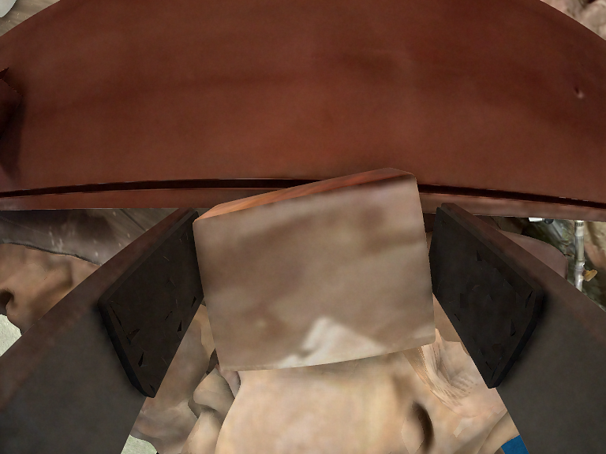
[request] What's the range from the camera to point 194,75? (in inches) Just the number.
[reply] 3.7
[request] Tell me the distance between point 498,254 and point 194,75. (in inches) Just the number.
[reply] 4.4
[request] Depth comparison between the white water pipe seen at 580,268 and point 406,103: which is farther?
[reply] white water pipe seen at 580,268
